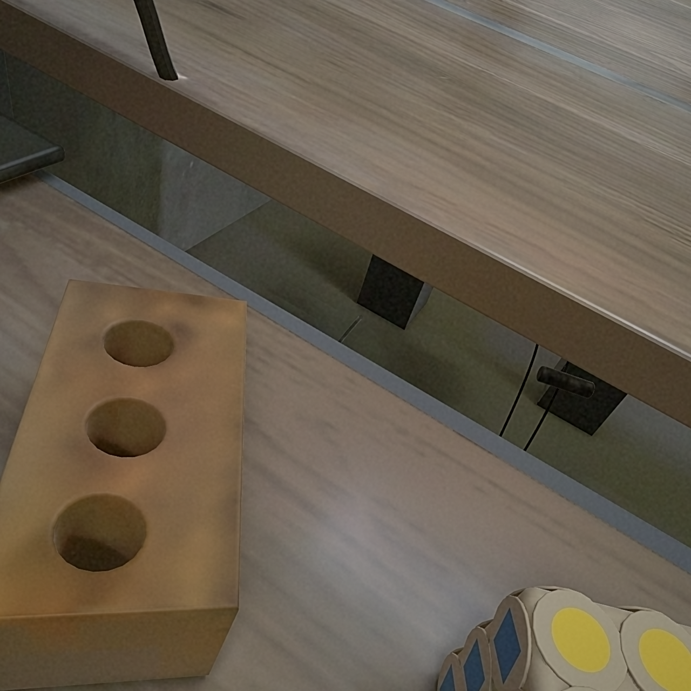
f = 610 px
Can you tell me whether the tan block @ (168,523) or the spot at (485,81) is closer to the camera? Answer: tan block @ (168,523)
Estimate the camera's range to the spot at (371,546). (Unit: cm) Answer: 18.5
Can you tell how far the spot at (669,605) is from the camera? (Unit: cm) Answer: 19.5
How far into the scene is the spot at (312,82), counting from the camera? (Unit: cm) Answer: 27.9
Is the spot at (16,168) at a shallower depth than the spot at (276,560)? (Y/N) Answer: N
